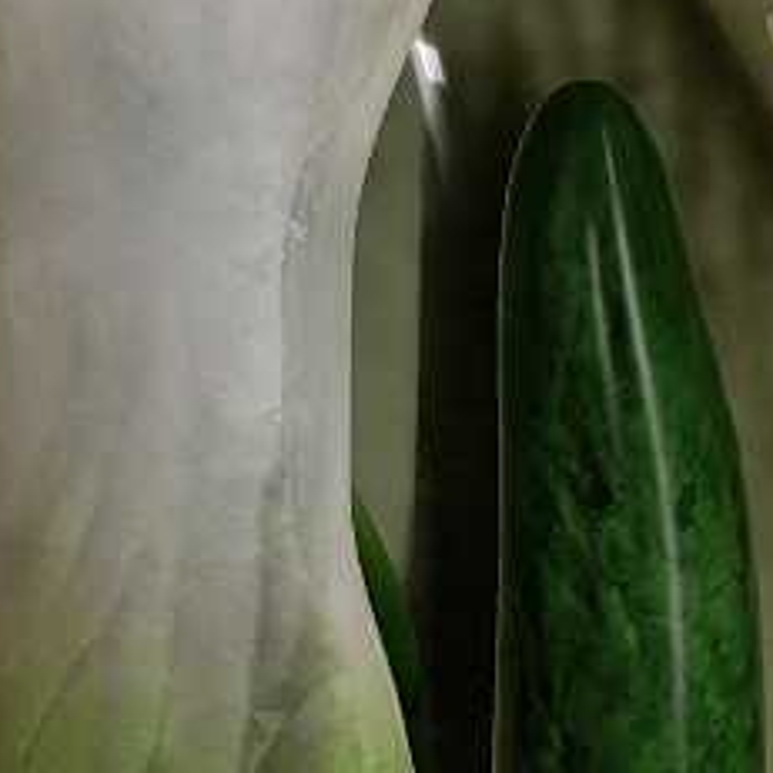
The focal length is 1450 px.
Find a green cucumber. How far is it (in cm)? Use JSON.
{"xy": [593, 453], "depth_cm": 13.8}
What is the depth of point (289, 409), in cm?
12.5
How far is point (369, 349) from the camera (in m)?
0.158
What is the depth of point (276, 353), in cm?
12.3
